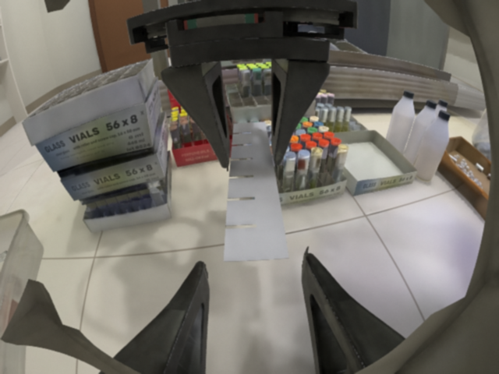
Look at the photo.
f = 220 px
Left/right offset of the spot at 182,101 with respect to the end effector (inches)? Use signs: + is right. -1.3
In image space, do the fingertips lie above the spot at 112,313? Yes.
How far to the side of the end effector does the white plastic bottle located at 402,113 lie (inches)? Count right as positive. 12.3
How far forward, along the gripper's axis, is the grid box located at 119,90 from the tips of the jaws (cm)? 12.7
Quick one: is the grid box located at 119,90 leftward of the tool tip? Yes.
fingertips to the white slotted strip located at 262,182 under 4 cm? No.
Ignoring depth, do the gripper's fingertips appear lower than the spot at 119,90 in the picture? Yes.
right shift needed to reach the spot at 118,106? No.
